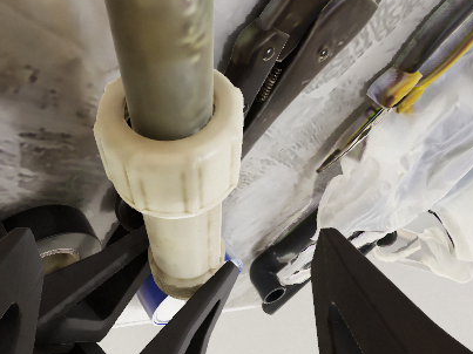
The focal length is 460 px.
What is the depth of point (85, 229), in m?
0.223
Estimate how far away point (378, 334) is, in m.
0.066
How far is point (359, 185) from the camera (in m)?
0.344
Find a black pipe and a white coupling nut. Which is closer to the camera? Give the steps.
Black pipe: at (271, 263), depth ≈ 44.9 cm
White coupling nut: at (150, 171), depth ≈ 10.8 cm
Depths: 10.8 < 44.9
Closer: white coupling nut
